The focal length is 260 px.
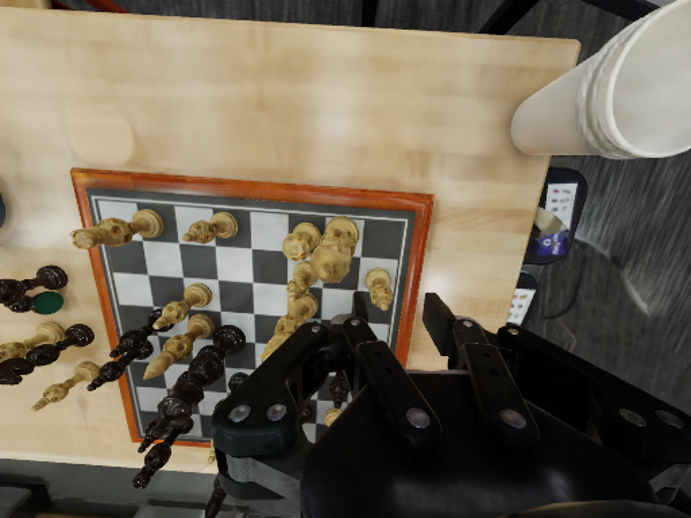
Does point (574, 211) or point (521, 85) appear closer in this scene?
point (521, 85)

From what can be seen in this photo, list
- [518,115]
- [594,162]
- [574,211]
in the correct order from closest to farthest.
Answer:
1. [518,115]
2. [574,211]
3. [594,162]

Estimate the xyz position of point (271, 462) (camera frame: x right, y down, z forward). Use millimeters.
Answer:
(-19, 53, 68)

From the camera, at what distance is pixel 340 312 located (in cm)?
29.8

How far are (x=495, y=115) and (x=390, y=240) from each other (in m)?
0.160

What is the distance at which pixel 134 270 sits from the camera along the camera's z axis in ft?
0.948

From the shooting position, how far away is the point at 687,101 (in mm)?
165

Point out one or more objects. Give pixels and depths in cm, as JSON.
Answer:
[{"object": "light wooden chess pawn", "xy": [377, 282], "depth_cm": 26.4}, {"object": "black chess pawn", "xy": [111, 374], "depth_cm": 27.0}]

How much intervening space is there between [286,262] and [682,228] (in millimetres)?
1953

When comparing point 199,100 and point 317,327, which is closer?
point 317,327

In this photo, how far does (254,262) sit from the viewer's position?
0.283 meters

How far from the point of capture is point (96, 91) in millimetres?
257

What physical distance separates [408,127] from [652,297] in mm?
1923

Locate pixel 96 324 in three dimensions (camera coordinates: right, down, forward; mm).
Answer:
(-325, 86, 335)

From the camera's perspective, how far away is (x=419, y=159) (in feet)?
0.877

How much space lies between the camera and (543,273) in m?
1.326

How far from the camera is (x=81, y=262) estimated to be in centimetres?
31.1

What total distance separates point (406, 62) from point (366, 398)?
28.6 centimetres
